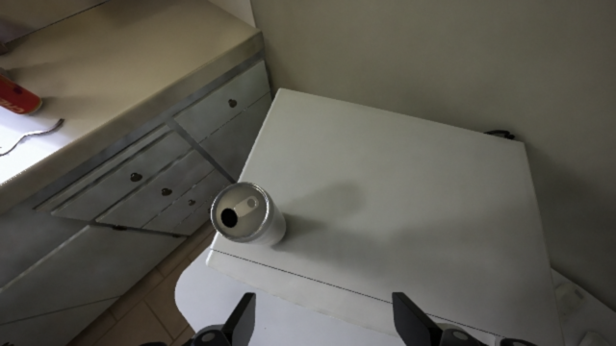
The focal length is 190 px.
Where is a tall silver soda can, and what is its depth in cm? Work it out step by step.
Location: (263, 223)
Opposite edges: (245, 243), (253, 183)
Span in pixels = √((253 − 245)² + (243 − 183)²) = 61 px
True span ≈ 5.7 cm
Distance = focal length × true span / span in pixels = 190 × 5.7 / 61 = 17.8 cm
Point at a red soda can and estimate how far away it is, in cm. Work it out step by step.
Location: (9, 89)
Opposite edges: (8, 110), (22, 87)
Span in pixels = √((22 − 8)² + (110 − 87)²) = 27 px
True span ≈ 6.8 cm
Distance = focal length × true span / span in pixels = 190 × 6.8 / 27 = 47.9 cm
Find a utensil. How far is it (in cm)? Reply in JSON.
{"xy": [56, 125], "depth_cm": 49.8}
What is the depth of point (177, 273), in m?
1.218
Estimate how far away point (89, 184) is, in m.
0.590
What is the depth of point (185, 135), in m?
0.731
